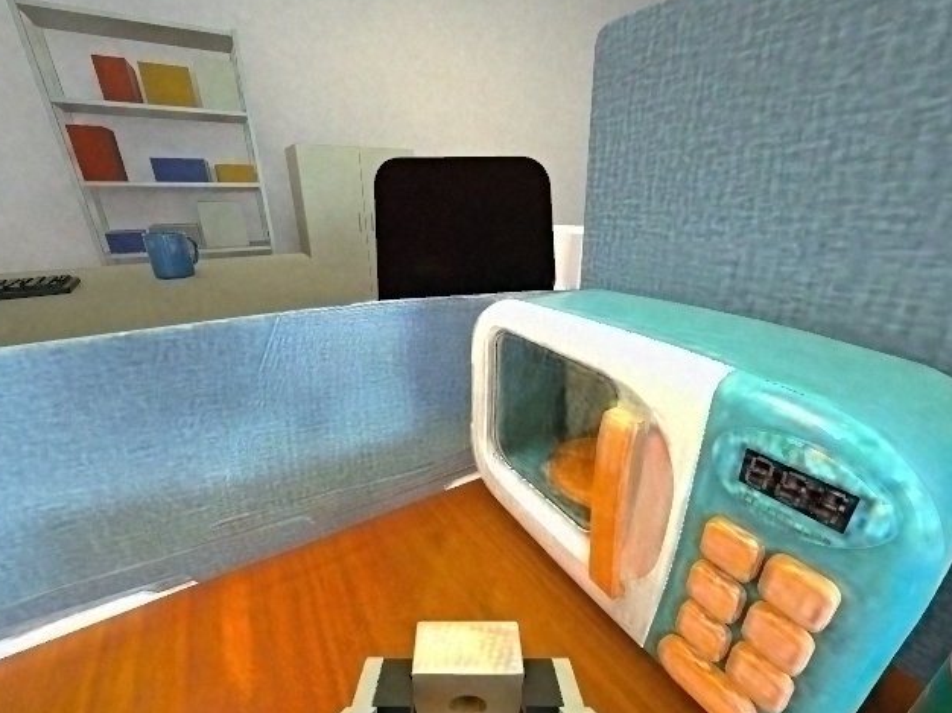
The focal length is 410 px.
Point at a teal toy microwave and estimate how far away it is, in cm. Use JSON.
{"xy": [755, 519], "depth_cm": 13.9}
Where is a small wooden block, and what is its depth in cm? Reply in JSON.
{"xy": [453, 657], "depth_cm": 11.0}
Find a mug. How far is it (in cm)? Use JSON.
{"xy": [160, 250], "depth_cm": 88.4}
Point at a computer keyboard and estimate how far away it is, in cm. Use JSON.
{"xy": [25, 286], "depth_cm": 75.9}
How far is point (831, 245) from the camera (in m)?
0.191
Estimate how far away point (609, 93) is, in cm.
27.4
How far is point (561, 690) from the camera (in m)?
0.105
